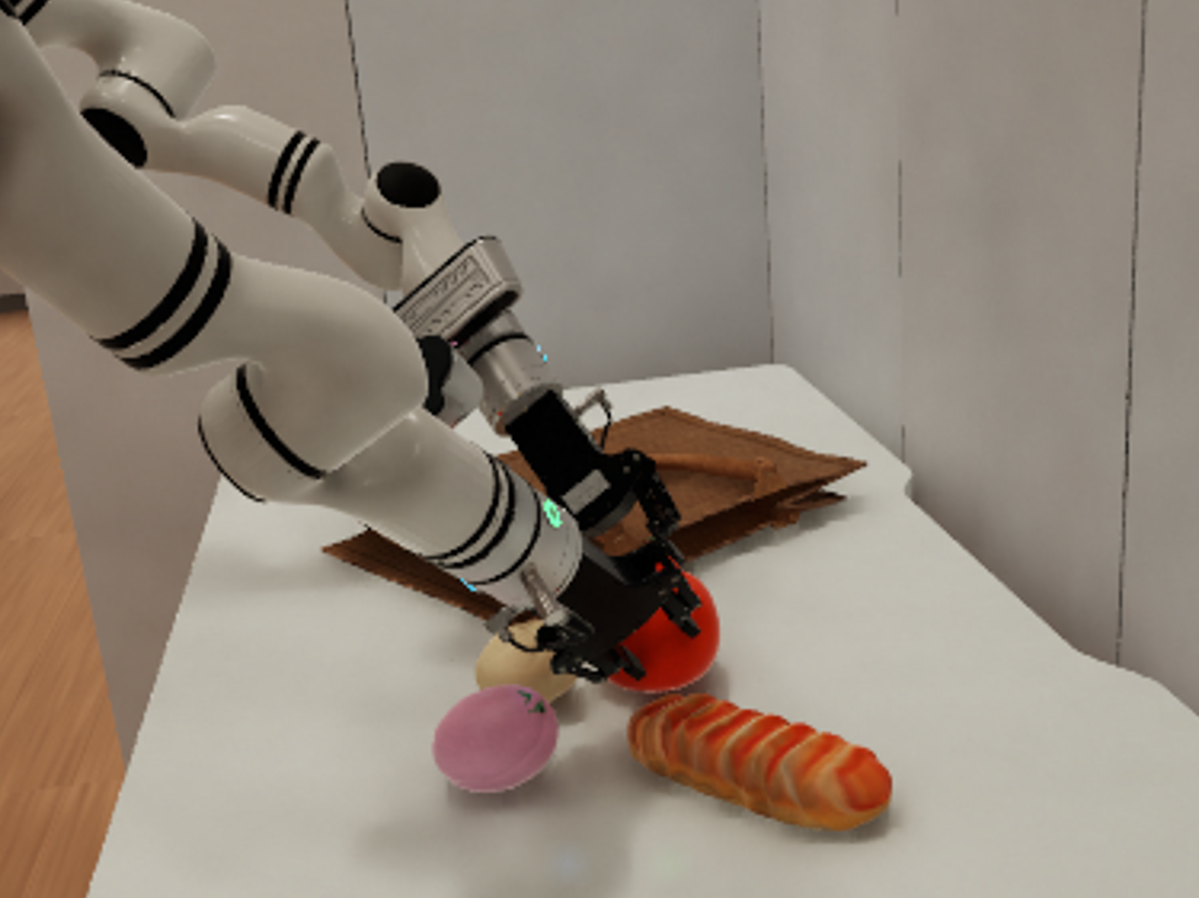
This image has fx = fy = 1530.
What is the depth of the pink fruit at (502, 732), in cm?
81.4
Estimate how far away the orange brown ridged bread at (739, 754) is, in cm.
83.2
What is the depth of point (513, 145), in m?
1.587
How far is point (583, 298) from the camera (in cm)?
165.6
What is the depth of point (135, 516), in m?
1.749
